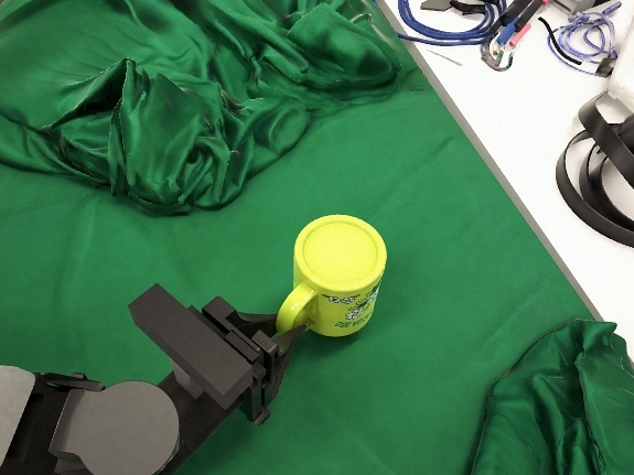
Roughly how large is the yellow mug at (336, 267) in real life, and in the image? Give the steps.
True span ~ 12.3 cm
Edges: (320, 333), (349, 216)
Span in pixels = sqrt((349 - 320)**2 + (333 - 216)**2) = 121 px
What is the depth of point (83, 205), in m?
0.644
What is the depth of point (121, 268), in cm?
59.7
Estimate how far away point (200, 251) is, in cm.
60.8
